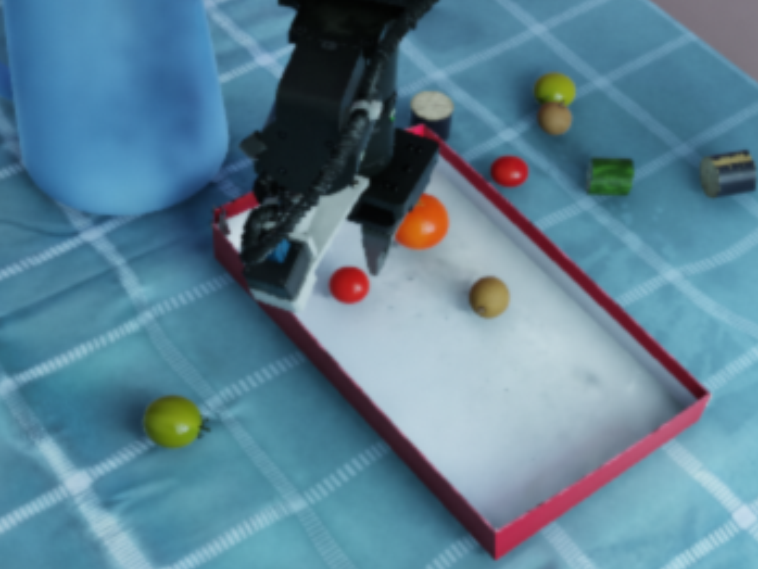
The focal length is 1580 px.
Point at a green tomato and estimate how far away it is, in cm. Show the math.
Position in the image: (177, 415)
Edge pixels: (152, 402), (193, 442)
Apparent size = sqrt((193 - 152)^2 + (442 - 402)^2) = 57 px
Physical size: about 3.6 cm
Depth = focal length * physical size / apparent size = 1580 * 3.6 / 57 = 99.8 cm
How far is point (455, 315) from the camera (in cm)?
108.8
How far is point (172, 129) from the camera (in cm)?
109.5
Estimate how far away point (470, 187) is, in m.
1.16
